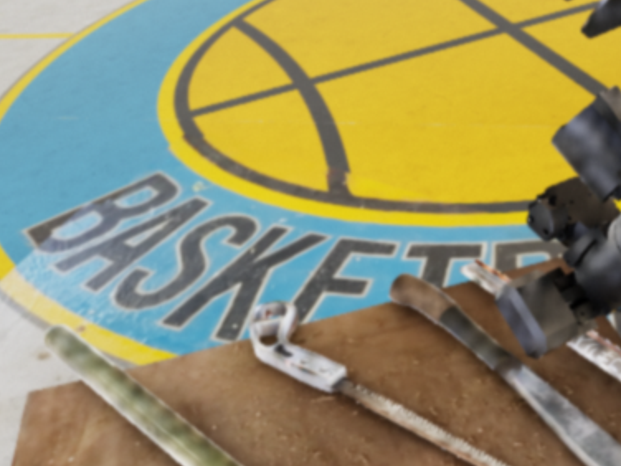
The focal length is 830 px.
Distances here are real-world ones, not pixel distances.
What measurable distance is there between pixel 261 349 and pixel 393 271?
1437 millimetres

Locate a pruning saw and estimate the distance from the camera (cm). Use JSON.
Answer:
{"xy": [291, 357], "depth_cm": 77.4}

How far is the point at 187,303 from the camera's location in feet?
7.489

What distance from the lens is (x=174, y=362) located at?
2.728 ft

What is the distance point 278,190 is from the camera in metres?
2.690

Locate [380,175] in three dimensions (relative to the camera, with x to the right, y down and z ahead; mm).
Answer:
(226, -179, 2640)

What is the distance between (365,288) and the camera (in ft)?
7.121

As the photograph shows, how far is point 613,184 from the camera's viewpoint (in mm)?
568

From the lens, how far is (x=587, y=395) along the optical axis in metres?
0.679

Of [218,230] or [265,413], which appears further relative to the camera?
[218,230]

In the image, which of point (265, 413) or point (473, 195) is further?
point (473, 195)

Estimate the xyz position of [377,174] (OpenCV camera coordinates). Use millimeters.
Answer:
(216, -185, 2653)

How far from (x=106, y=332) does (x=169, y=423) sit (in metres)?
1.584

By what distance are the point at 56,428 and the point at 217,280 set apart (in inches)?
61.35

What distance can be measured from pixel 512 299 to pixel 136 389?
1.152 feet

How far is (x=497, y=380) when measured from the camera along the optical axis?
28.20 inches

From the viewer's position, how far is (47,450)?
0.766 m

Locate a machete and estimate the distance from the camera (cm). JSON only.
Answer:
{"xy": [448, 314], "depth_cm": 77.5}
